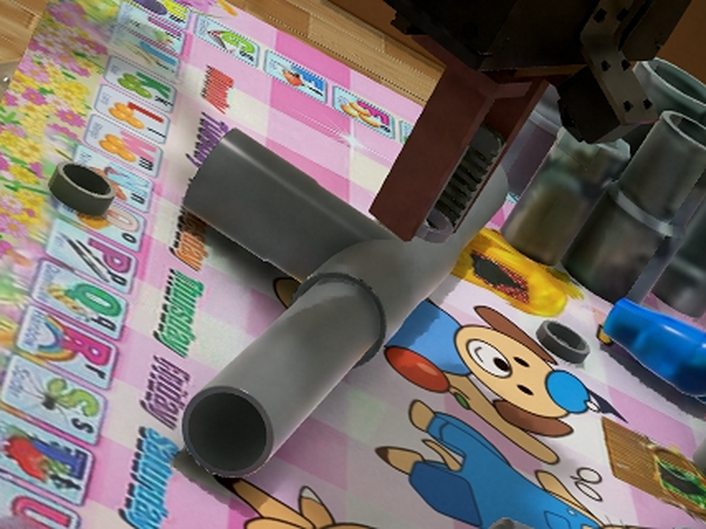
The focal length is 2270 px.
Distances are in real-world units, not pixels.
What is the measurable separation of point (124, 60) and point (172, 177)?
0.349 feet

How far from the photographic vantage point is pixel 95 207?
0.840 metres

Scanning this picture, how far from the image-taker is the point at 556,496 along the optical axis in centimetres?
84.6

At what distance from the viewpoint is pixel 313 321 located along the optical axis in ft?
2.545

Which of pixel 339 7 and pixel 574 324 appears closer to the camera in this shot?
pixel 574 324

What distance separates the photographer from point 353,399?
2.710 ft

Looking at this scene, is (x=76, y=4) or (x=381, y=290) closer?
(x=381, y=290)

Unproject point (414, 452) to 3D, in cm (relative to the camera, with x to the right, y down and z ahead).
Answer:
(2.2, 6.7, 81.5)

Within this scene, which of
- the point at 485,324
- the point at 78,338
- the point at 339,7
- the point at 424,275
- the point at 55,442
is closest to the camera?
the point at 55,442

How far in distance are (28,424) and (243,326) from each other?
154 mm

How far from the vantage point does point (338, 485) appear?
762 mm

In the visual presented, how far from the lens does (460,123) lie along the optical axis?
2.596 ft

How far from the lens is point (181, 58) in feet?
3.421

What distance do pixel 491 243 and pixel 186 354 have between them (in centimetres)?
29.2

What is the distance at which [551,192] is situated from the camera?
3.427ft

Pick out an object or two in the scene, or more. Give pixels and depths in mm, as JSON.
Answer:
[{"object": "blue plastic valve", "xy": [652, 341], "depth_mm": 990}, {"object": "gray coupling", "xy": [536, 237], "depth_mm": 1051}]

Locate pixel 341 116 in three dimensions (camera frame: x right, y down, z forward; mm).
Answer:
(-6, -71, 1091)
